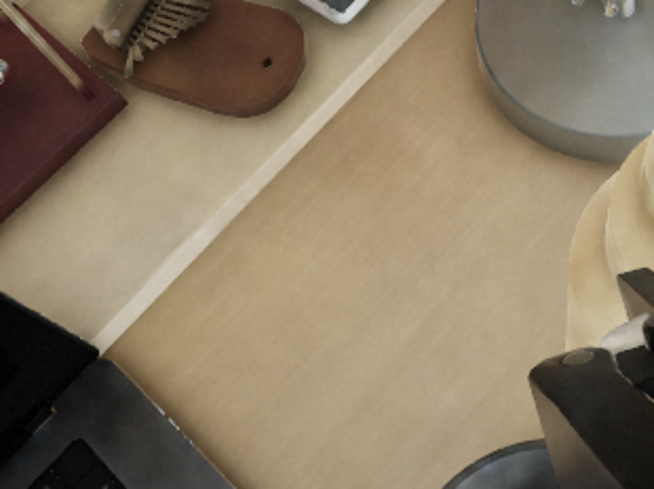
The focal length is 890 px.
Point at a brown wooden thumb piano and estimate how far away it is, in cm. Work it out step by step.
Pixel: (171, 57)
Edges: (95, 19), (301, 75)
Apparent span = √((301 − 95)² + (75 − 19)²) = 213 px
Actual span ≈ 14.1 cm
Distance = focal length × actual span ÷ apparent span = 890 × 14.1 ÷ 213 = 58.9 cm
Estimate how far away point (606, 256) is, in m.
0.273
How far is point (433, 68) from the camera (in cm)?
56.8
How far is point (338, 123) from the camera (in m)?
0.561
